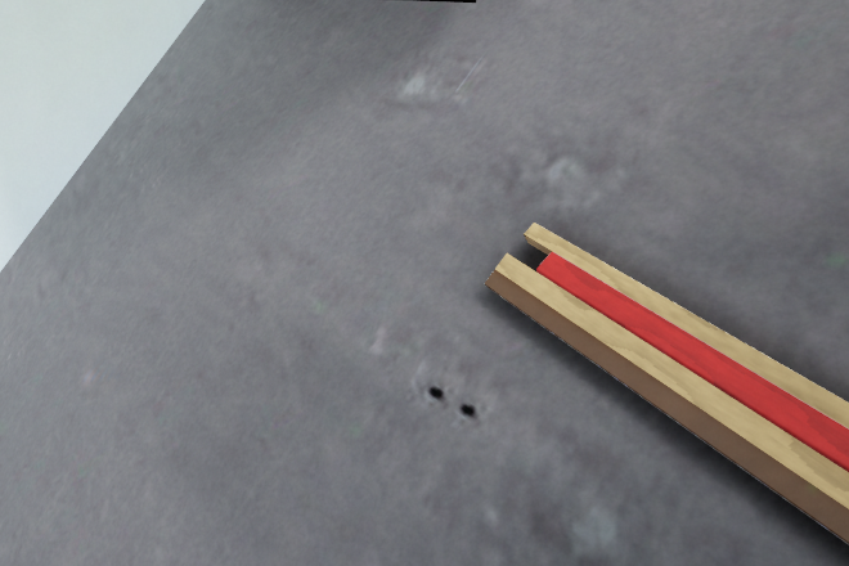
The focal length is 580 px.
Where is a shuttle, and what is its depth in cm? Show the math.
Pixel: (736, 409)
Opposite edges: (685, 428), (745, 343)
Size in pixels = √((745 − 685)² + (428 − 343)²) = 104 px
True size ≈ 2.2 cm
Depth = focal length × true size / size in pixels = 580 × 2.2 / 104 = 12.3 cm
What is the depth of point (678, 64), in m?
0.166
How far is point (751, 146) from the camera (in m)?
0.147
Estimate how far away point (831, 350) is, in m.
0.122
